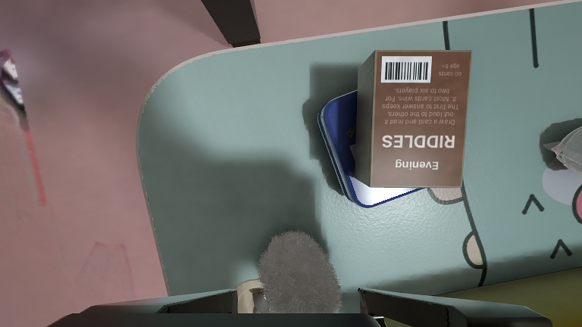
distance camera the blue tin case near 333,157
approx. 13.3 cm
Along the gripper's pointing direction, how far is the fingertip plane from the spot at pixel 414,250?
approx. 3.3 cm
whats the distance to the spot at pixel 505,174 from the gripper fingers
approx. 15.1 cm
Move the end effector until it points at the blue tin case near 333,157 — how far in each direction, sideways and vertical?
right: 2.0 cm, up: 7.5 cm
from the fingertips, is the spot at pixel 414,244 under 10 cm away
Yes or no?
yes
How much should the hand move in the plane at right angles to the fingers to point right at the spot at pixel 414,250?
right: 7.7 cm, up: 1.6 cm
